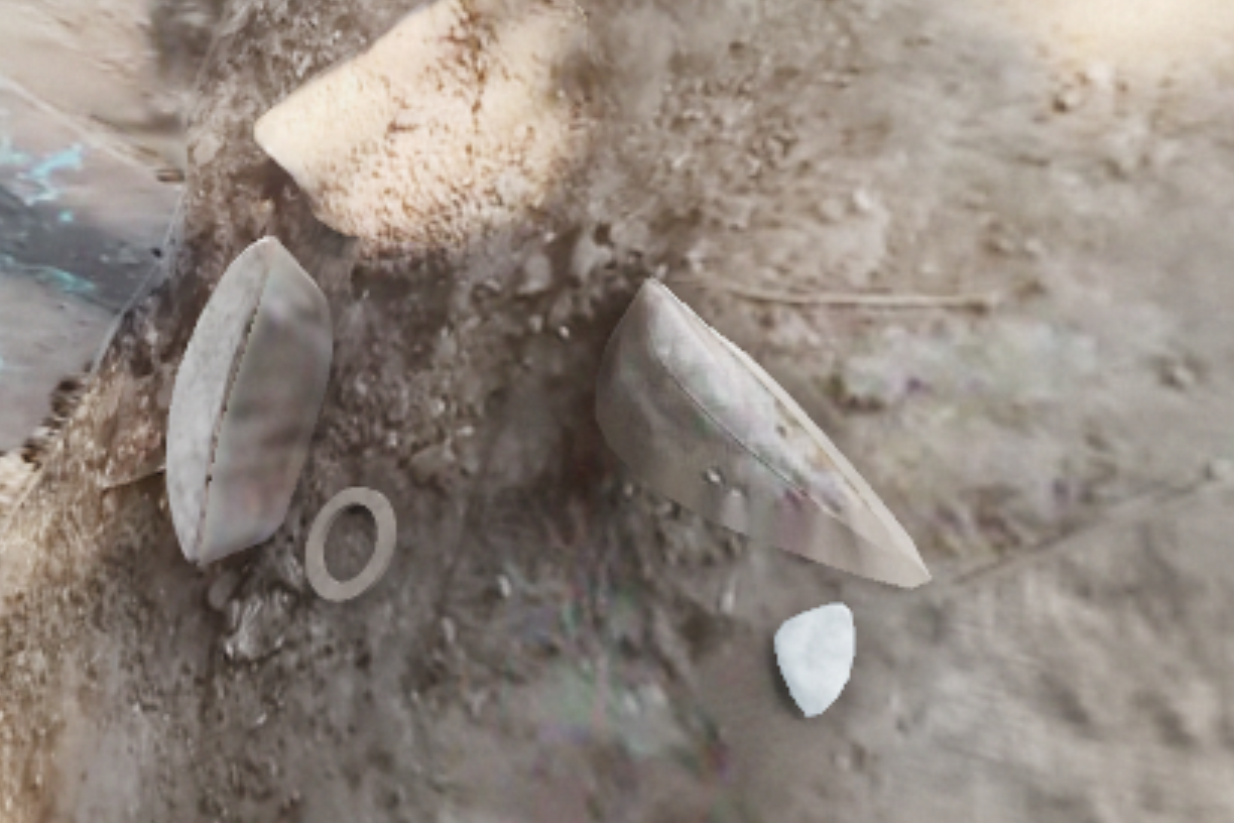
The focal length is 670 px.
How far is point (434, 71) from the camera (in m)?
0.234
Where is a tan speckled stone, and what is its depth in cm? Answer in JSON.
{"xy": [458, 59], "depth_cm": 23.1}
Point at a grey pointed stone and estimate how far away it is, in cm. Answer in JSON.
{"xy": [273, 403], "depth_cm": 20.4}
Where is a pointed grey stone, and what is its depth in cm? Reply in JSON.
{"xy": [787, 485], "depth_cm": 13.8}
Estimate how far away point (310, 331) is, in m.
0.220
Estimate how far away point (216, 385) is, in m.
0.193
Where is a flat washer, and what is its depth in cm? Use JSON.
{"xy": [382, 555], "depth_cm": 18.7}
